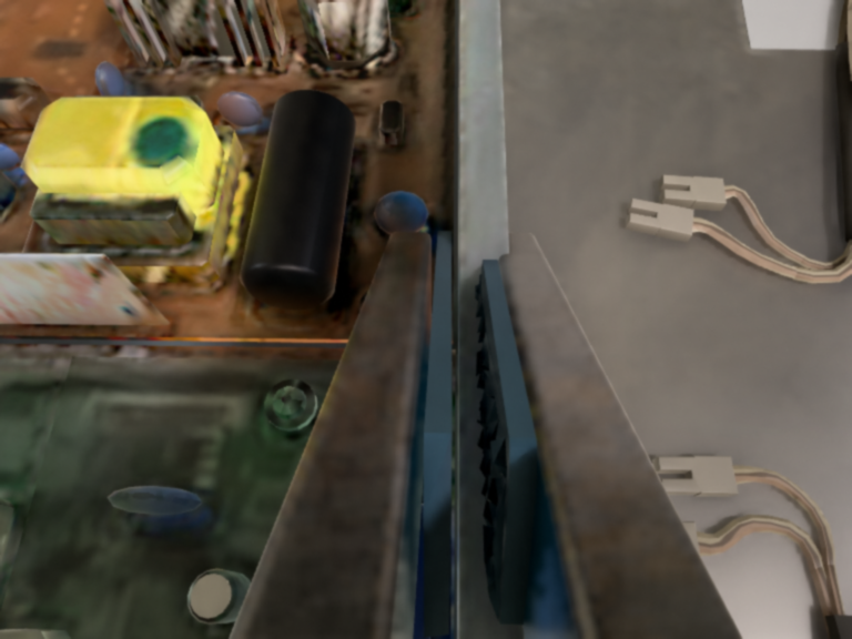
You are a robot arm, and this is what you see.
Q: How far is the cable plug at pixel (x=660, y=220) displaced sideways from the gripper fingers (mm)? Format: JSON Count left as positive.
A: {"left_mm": -42}
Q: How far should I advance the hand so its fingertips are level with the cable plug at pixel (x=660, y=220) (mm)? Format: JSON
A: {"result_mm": 40}
